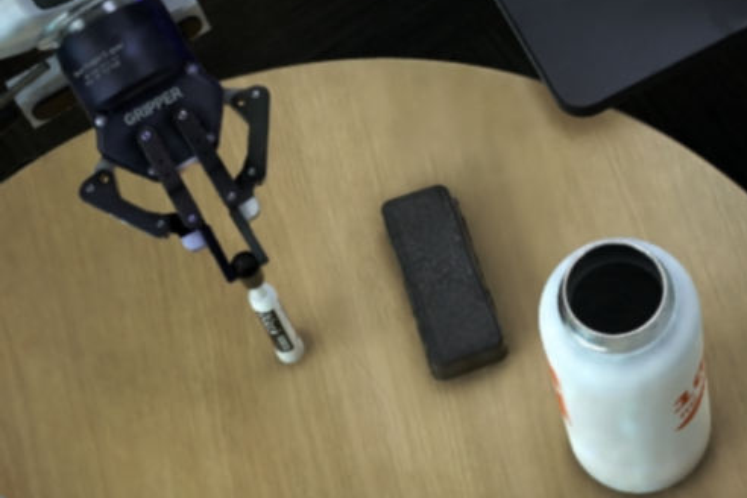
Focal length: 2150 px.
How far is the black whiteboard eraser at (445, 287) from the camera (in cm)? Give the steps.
Real size ≈ 12.8 cm
Endpoints: (414, 191), (473, 370)
Size in pixels = √((473 - 414)² + (370 - 191)²) = 188 px
Distance = focal length · real size / size in pixels = 2150 · 12.8 / 188 = 146.4 cm
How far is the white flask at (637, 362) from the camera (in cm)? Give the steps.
Real size ≈ 8.8 cm
Endpoints: (554, 384), (704, 346)
Size in pixels = √((704 - 554)² + (384 - 346)²) = 155 px
Distance = focal length · real size / size in pixels = 2150 · 8.8 / 155 = 122.1 cm
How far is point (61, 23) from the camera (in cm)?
128.4
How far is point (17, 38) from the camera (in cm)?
126.2
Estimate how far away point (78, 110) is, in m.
2.297
